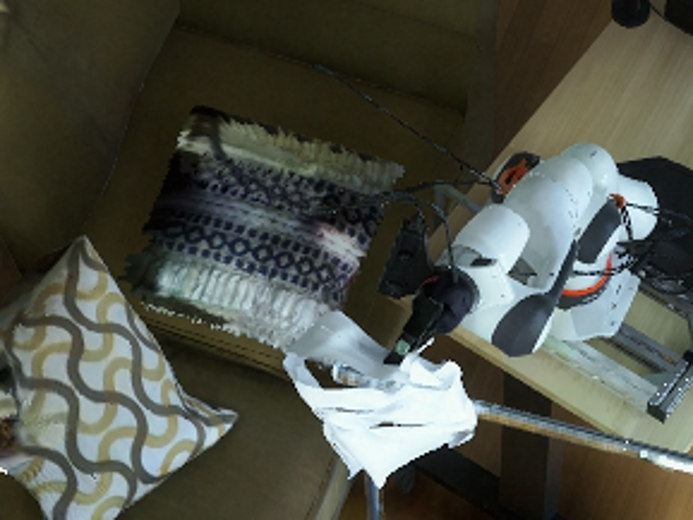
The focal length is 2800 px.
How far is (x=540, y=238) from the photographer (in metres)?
4.146

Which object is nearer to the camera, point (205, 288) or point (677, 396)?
point (677, 396)

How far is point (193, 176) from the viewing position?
211.16 inches

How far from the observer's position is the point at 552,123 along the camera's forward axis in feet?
17.195

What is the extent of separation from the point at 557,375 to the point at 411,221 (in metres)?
1.173

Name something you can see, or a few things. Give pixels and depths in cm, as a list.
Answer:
- wave pattern pillow (63, 372): 503.1 cm
- white cloth (444, 410): 382.4 cm

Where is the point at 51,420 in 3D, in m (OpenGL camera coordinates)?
(-0.526, -0.287, -5.007)

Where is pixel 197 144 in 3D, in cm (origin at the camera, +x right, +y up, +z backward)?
(-28.5, 22.0, -539.4)

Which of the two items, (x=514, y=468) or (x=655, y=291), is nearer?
(x=655, y=291)

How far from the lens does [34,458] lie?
5.001 meters

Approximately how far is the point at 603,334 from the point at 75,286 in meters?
0.961

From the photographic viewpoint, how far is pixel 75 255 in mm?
5116

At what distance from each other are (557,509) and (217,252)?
0.865 meters

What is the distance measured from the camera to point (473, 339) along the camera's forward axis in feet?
16.430

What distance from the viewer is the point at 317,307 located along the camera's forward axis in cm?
521.2

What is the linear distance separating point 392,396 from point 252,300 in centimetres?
144.2

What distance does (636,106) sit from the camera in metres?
5.255

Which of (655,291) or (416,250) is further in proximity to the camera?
(655,291)
